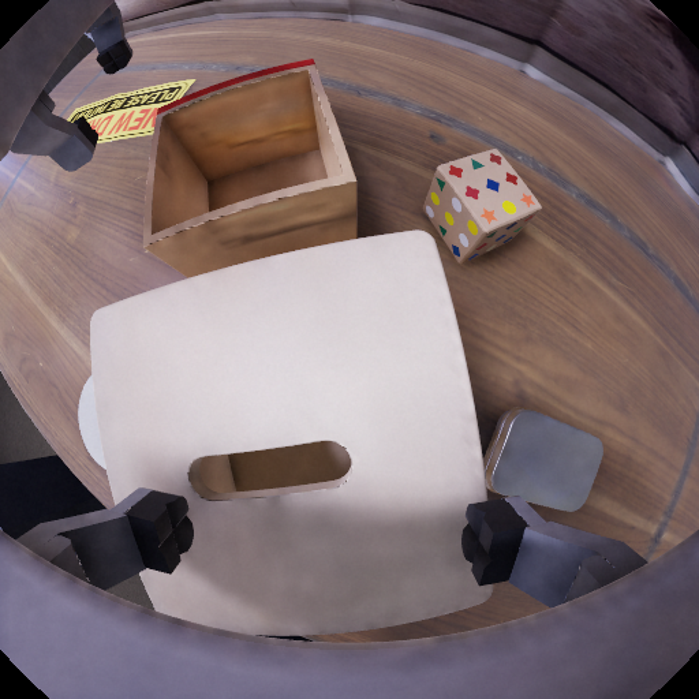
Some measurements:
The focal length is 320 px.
> For this photo, is point column 165, row 66 or the light brown cube seen at column 485, row 186 closer to the camera? Reply in plain English.
Should be the light brown cube seen at column 485, row 186.
> Does point column 677, row 310 or point column 514, row 82 sit farther from the camera? Answer in a sentence.
The more distant is point column 514, row 82.
> What's the depth of point column 354, row 137 in this frame? Tell me briefly.
Somewhere near 23.8 cm.
> Which is more close to camera, point column 559, row 204 or point column 163, row 238? Answer in a sentence.
I'd say point column 163, row 238.
> Give the 3D distance separating the light brown cube seen at column 485, row 186 and point column 165, row 66. Tell me briefly.
Estimated: 47.3 cm.
> Distance of point column 616, row 142 from the lens? Answer in a sentence.
That's 24.0 cm.
> Next, the distance between point column 163, row 238 and point column 354, row 137. Answer in a sentence.
It's about 19.5 cm.
